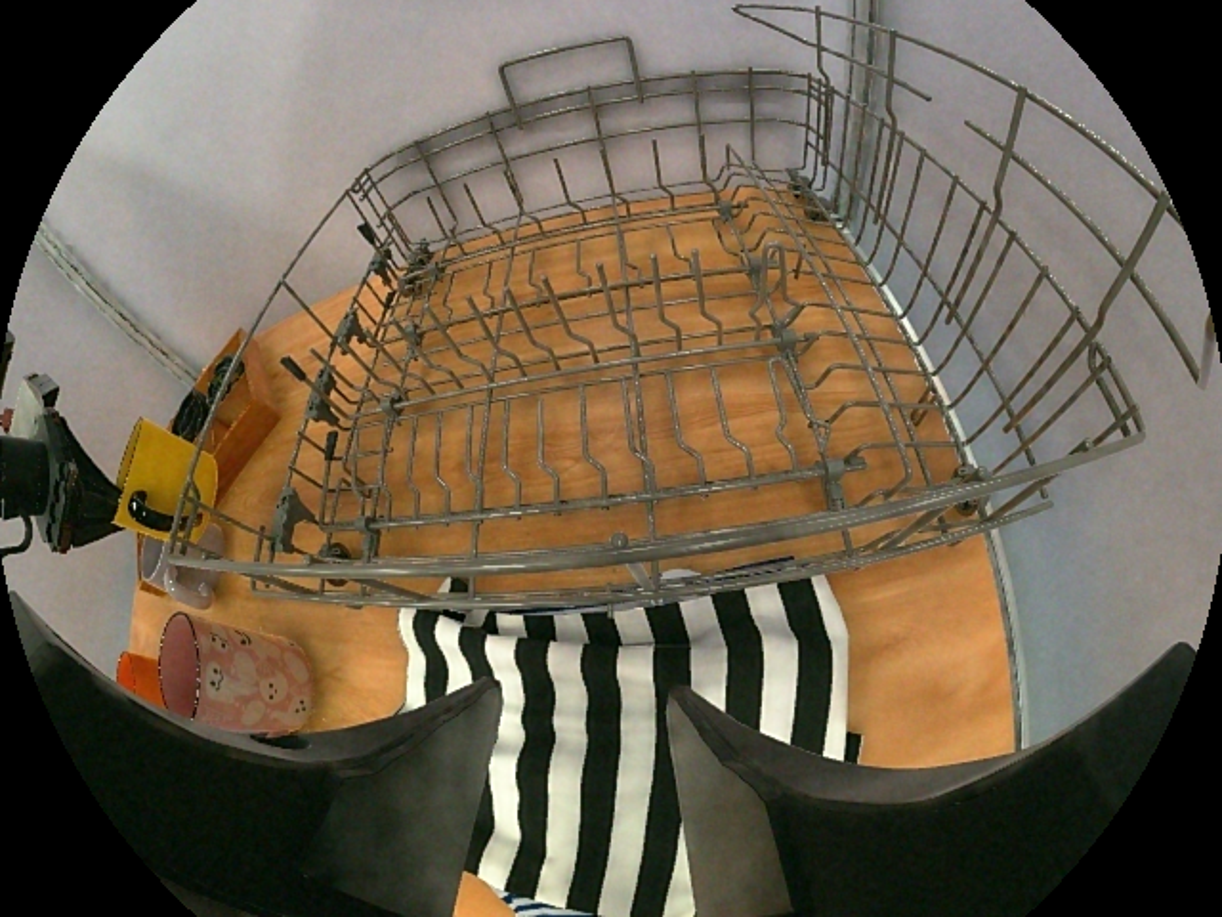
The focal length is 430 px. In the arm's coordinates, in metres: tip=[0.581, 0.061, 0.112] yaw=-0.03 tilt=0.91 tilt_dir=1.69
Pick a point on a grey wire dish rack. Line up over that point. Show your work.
Grey wire dish rack: at (632, 553)
Going straight down, the gripper lands at: (635, 667)
Gap right in the picture ≈ 0.016 m
Gap up in the picture ≈ 0.031 m
Picture right, in the arm's axes = (cos(yaw), sin(yaw)) = (cos(-0.03), sin(-0.03)) = (1.000, -0.030)
Picture up, in the arm's axes = (-sin(yaw), cos(yaw)) = (0.030, 1.000)
Move = gap right * picture right + gap up * picture up = 0.016 * (1.000, -0.030) + 0.031 * (0.030, 1.000) = (0.017, 0.031) m
New position = tip + move = (0.581, 0.061) + (0.017, 0.031) = (0.598, 0.092) m
Distance to move = sqrt(0.017^2 + 0.031^2) = 0.035 m
Already lined up (within 0.02 m)? 0.035 >= 0.02, so no
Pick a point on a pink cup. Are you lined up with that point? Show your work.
Pink cup: at (199, 663)
Going straight down, the gripper lands at: (635, 667)
Gap right in the picture ≈ -0.269 m
Gap up in the picture ≈ -0.042 m
Picture right, in the arm's axes = (cos(yaw), sin(yaw)) = (cos(-0.03), sin(-0.03)) = (1.000, -0.030)
Picture up, in the arm's axes = (-sin(yaw), cos(yaw)) = (0.030, 1.000)
Move = gap right * picture right + gap up * picture up = -0.269 * (1.000, -0.030) + (-0.042) * (0.030, 1.000) = (-0.270, -0.034) m
New position = tip + move = (0.581, 0.061) + (-0.270, -0.034) = (0.311, 0.027) m
Distance to move = sqrt((-0.270)^2 + (-0.034)^2) = 0.272 m
Lined up (within 0.02 m)? 0.272 >= 0.02, so no
